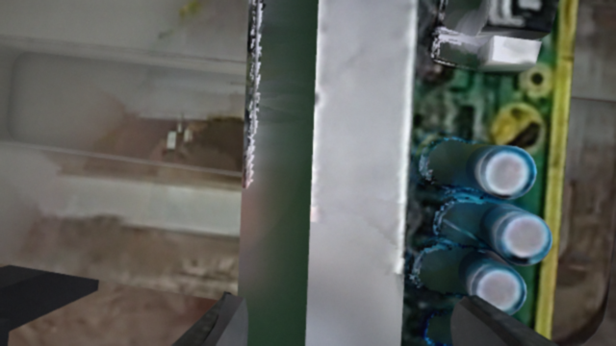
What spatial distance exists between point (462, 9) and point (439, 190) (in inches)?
2.54

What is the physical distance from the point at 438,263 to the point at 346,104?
0.073 metres

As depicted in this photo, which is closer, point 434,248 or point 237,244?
point 434,248

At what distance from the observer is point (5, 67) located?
0.346m

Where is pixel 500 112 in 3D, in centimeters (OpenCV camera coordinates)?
(6.7, -2.1, 18.3)

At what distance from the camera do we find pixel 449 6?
0.182 m

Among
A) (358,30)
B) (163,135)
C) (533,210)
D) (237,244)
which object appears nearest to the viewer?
(358,30)

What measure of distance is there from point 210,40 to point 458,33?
5.52 inches

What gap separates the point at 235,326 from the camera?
0.106 meters

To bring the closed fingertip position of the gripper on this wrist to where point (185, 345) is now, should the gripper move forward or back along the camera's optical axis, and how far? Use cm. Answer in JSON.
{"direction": "back", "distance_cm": 3.0}

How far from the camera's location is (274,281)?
195 millimetres

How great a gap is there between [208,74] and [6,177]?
0.134 meters

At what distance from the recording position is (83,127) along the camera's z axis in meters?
0.349

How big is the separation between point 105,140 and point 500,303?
10.90 inches

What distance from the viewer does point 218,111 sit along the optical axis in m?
0.337

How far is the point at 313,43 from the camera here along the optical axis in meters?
0.189

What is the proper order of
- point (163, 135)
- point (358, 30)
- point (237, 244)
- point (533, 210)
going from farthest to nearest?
point (163, 135), point (237, 244), point (533, 210), point (358, 30)

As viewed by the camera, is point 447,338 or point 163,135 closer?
point 447,338

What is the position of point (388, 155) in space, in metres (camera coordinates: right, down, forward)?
(0.024, -0.005, 0.154)

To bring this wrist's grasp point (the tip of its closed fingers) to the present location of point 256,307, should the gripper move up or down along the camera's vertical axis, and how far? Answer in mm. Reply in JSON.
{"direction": "down", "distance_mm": 24}

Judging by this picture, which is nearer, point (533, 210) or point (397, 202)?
point (397, 202)

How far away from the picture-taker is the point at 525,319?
18.6 centimetres

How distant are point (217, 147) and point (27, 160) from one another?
4.33 inches

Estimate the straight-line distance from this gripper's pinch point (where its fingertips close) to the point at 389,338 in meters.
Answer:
0.048

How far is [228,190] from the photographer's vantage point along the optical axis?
0.936 feet

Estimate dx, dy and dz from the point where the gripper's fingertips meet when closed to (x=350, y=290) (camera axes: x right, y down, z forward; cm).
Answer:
(0.4, 0.9, 4.0)

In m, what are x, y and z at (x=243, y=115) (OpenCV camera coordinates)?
(-0.042, -0.037, 0.334)
